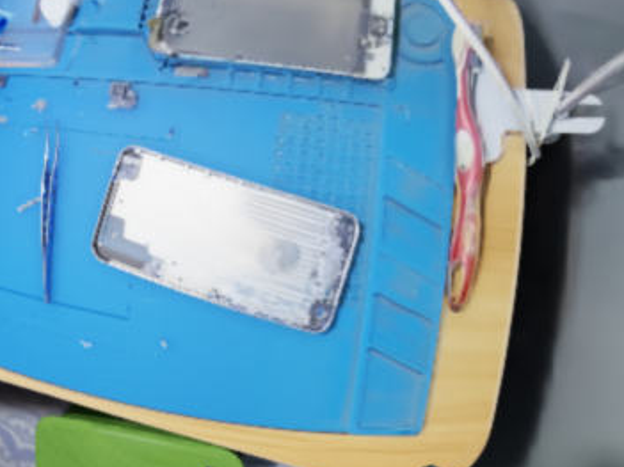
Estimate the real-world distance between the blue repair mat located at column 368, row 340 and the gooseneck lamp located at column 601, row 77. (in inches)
A straight line from the blue repair mat located at column 368, row 340 to the gooseneck lamp located at column 601, row 77 would be 8.0 inches long.
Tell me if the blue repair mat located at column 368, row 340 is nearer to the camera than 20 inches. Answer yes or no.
Yes.
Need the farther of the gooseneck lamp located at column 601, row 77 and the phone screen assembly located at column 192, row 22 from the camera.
Depth comparison of the gooseneck lamp located at column 601, row 77 and the phone screen assembly located at column 192, row 22: the farther is the phone screen assembly.
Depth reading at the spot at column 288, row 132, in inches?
The camera's distance to the spot at column 288, row 132 comes out to 10.8 inches.
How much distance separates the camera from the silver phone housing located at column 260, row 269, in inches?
By my estimate, the silver phone housing located at column 260, row 269 is 10.8 inches from the camera.
